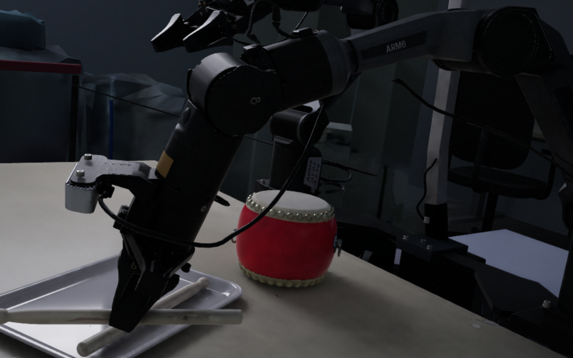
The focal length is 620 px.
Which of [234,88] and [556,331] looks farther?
[556,331]

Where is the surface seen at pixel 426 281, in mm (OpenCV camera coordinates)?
(233, 170, 1034)

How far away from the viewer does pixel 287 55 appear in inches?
20.33

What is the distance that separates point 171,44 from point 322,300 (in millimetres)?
481

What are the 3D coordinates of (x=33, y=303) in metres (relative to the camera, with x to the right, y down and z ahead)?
(-0.278, 0.137, 0.684)

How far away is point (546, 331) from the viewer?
0.743m

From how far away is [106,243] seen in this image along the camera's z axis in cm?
90.7

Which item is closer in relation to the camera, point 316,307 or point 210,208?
point 316,307

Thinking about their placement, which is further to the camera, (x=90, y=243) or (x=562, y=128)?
(x=90, y=243)

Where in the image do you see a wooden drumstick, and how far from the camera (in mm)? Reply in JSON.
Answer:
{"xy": [88, 349], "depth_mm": 578}

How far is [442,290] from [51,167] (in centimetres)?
83.1

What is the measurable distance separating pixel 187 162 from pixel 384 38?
20.3cm

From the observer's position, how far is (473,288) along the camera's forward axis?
1.025 metres

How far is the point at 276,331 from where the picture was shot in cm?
69.5

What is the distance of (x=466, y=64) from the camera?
593mm

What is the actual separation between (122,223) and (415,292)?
514 millimetres

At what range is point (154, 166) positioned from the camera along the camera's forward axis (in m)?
1.443

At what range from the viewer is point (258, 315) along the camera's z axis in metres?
0.731

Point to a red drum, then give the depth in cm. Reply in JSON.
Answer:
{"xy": [302, 225], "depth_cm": 80.1}
